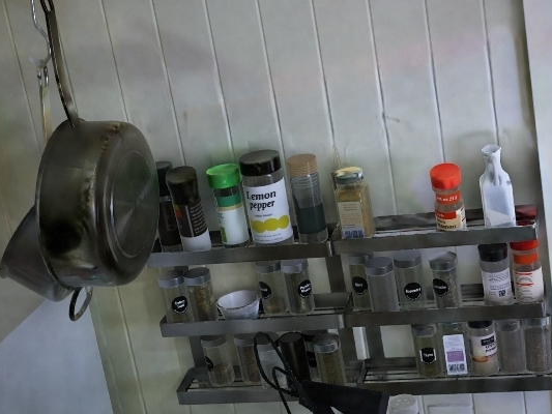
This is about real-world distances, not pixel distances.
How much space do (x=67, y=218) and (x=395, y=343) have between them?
63.9 cm

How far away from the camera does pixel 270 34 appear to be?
1800mm

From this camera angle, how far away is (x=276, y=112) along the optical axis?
6.055 ft

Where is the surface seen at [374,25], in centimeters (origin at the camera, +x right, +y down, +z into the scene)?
(14.7, -27.2, 175.7)

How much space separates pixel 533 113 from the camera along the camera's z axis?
5.739ft

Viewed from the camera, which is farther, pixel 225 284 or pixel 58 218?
pixel 225 284

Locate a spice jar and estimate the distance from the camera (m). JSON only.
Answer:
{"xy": [381, 267], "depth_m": 1.807}

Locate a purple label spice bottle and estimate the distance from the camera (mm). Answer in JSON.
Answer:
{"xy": [453, 347], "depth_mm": 1860}

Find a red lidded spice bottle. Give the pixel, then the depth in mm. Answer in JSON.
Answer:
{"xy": [451, 211], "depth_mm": 1738}

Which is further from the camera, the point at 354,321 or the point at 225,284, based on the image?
the point at 225,284

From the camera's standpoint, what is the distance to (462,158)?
5.907ft

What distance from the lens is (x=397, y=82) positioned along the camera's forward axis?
1.781m

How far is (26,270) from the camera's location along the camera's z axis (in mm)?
1683

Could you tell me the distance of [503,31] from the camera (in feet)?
5.630

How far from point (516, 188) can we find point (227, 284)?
0.508 m

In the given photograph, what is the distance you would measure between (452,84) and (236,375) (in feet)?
2.099

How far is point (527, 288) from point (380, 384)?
0.283 m

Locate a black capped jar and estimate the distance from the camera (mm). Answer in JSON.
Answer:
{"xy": [499, 274], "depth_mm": 1778}

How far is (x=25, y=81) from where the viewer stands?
6.316 ft

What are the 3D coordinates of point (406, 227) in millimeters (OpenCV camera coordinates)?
(207, 32, 1859)

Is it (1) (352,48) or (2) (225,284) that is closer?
(1) (352,48)

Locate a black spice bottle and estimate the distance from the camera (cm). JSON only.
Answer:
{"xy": [198, 226], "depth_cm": 186.0}
